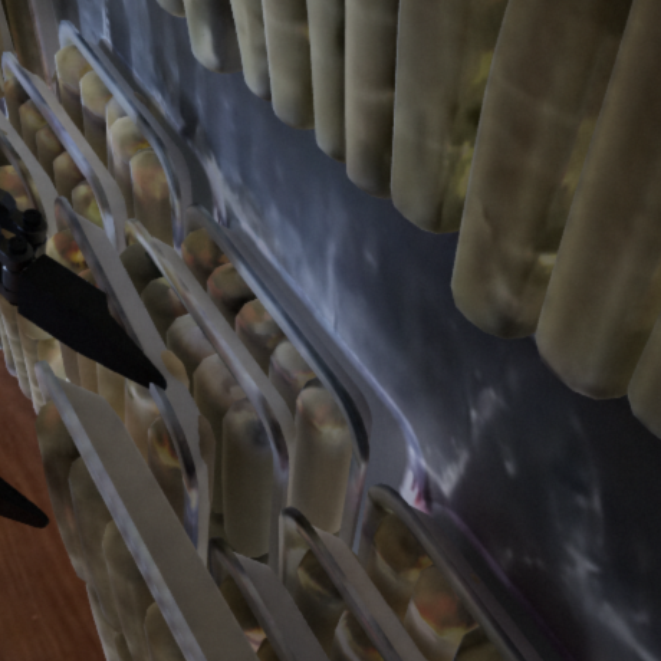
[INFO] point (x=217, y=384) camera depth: 12.1 in.
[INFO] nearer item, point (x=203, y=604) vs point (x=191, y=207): Point (x=203, y=604).
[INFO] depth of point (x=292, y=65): 9.2 in.
